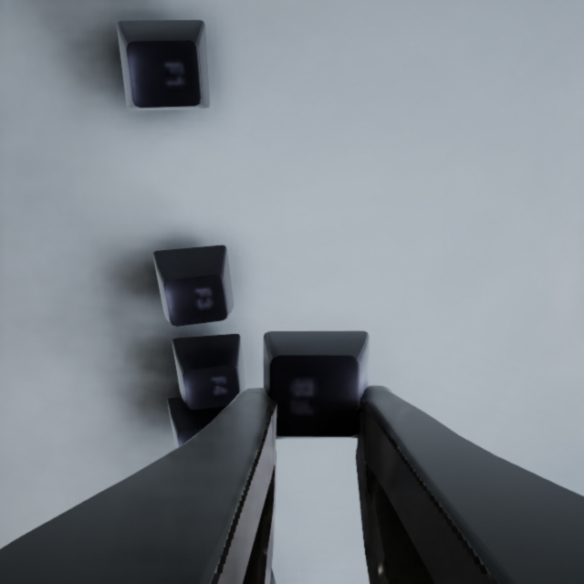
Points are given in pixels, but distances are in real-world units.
A straight line from the spot at (347, 7) to the spot at (434, 464) would be 10.4 centimetres long.
The straight-line distance between the spot at (133, 448) and the spot at (419, 171) is 11.2 centimetres.
Of the spot at (347, 7) and the spot at (133, 448), the shallower in depth is the spot at (347, 7).
Of the spot at (361, 261) and the spot at (371, 48), nearest the camera position is the spot at (371, 48).
In the real scene, the spot at (361, 261) and the spot at (371, 48) are separated by 5.1 centimetres, point to point.
Between the spot at (419, 171) and the spot at (434, 464), the one that comes first in depth is the spot at (434, 464).
Along the camera's viewing axis, the spot at (305, 186) is 15.1 centimetres out.
